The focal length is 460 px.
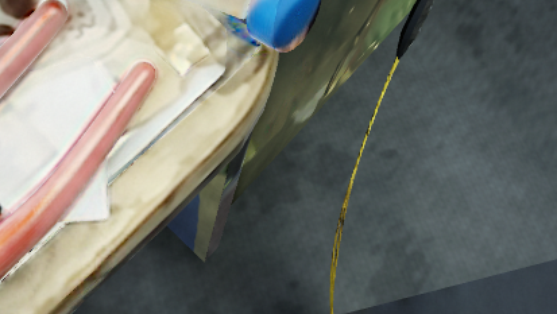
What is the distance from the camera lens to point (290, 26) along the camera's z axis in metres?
0.175

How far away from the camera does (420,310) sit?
36.7cm

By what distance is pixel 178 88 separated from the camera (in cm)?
19.9

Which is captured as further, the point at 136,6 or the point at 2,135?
the point at 136,6

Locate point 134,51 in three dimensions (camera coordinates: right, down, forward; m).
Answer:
(-0.063, -0.046, 0.199)

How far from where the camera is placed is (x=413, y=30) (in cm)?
51.9

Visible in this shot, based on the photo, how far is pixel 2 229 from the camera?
0.154 metres

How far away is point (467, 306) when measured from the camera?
1.014ft

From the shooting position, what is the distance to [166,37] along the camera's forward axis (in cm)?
20.5

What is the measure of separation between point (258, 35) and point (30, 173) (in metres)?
0.103

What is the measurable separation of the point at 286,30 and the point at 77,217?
0.352 ft

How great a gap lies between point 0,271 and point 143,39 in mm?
110

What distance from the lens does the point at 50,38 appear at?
0.628 ft

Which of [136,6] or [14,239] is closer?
[14,239]

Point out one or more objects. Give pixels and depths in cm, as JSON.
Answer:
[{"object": "yellow cord", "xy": [422, 4], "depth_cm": 50.6}]

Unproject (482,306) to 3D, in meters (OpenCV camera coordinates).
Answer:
(0.127, 0.094, 0.295)

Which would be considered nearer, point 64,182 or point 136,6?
point 64,182

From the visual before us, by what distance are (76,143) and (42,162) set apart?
0.048 ft
